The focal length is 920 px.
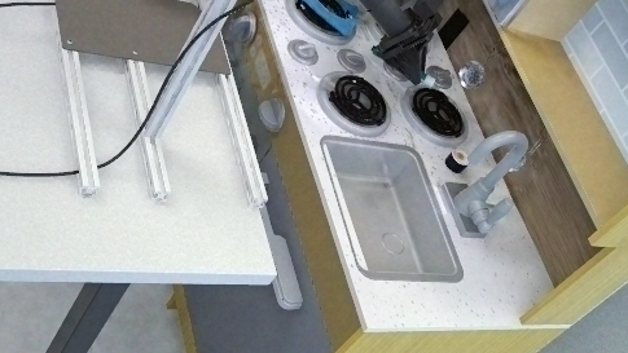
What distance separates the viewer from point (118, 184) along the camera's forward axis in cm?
109.8

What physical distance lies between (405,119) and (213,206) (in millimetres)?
490

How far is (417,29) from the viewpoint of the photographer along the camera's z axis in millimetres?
1419

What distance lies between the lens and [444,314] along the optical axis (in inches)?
50.67

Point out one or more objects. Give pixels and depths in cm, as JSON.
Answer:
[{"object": "blue cloth", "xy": [314, 3], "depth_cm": 154.7}, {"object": "silver slotted ladle", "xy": [479, 70], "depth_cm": 157.6}, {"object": "tap spout", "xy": [503, 170], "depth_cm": 135.9}]

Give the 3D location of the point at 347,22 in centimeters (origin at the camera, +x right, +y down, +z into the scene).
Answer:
(5.8, -26.4, 157.5)

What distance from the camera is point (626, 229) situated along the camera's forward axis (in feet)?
3.834

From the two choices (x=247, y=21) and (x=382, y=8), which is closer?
(x=382, y=8)

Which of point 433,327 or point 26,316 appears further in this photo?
point 26,316

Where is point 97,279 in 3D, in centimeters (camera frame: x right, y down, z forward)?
(-23.7, 11.4, 102.6)

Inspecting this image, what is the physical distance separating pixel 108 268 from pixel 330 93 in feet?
1.798

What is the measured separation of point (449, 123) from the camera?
155.1cm

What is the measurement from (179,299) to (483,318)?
65.3 cm

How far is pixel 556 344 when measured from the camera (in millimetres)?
1538

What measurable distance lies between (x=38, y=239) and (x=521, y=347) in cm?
77.6

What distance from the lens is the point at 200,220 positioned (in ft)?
3.681

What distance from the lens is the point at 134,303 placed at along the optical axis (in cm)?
179.3

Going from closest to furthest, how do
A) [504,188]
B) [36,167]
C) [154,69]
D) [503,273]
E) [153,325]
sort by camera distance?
[36,167], [154,69], [503,273], [504,188], [153,325]
